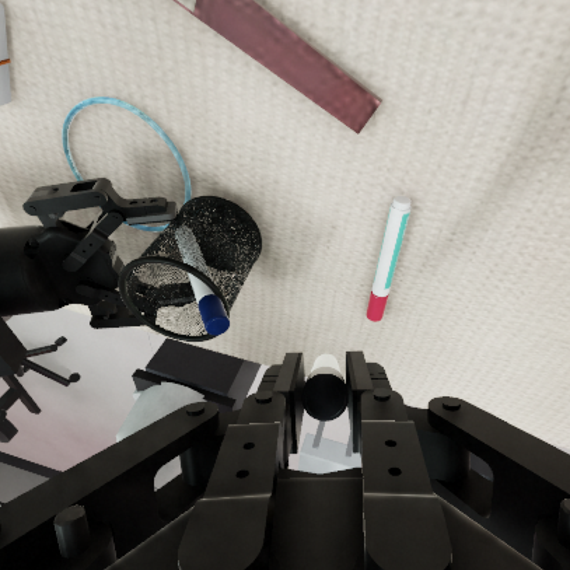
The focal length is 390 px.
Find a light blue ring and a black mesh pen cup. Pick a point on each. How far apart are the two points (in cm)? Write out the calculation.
Light blue ring: pixel (154, 126), depth ~ 32.9 cm
Black mesh pen cup: pixel (216, 228), depth ~ 32.1 cm
Gap in the image plane ~ 10.3 cm
Depth gap = 32.9 - 32.1 = 0.8 cm
Distance = sqrt(gap in the image plane**2 + depth gap**2) = sqrt(10.3**2 + 0.8**2) = 10.3 cm
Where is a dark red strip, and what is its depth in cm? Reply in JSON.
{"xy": [234, 10], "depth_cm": 25.3}
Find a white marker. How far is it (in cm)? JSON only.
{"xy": [383, 268], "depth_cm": 35.2}
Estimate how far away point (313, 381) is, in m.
0.144
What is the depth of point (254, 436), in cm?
8.6
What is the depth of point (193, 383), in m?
0.615
